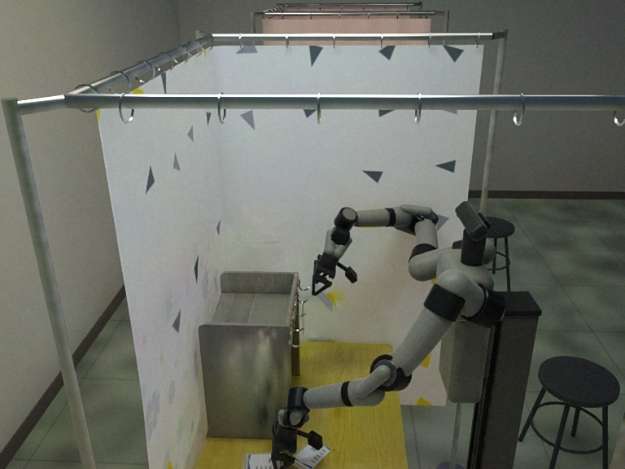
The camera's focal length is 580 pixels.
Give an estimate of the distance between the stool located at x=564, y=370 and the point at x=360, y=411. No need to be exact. 1.1 m.
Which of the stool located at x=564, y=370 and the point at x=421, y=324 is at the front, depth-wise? The point at x=421, y=324.
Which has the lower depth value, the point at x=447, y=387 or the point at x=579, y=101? The point at x=579, y=101.
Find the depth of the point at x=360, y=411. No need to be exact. 1.9 m.
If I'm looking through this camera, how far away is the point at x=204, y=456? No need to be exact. 1.7 m.
